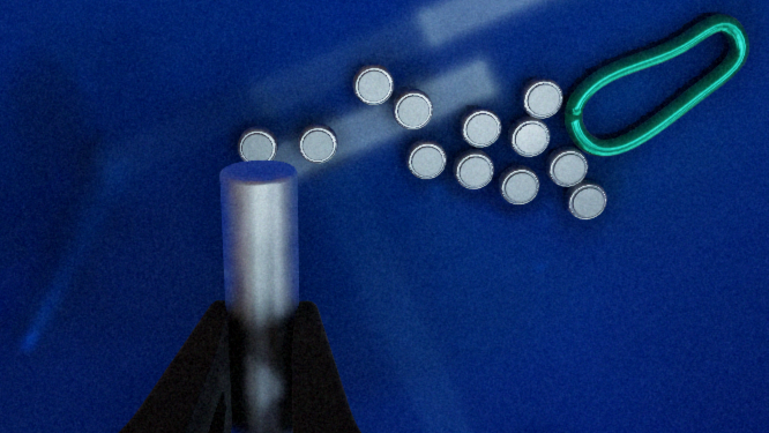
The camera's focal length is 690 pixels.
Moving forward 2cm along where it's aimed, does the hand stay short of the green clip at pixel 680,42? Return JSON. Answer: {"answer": true}
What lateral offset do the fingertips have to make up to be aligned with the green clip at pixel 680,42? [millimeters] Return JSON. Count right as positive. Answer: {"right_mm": 91}
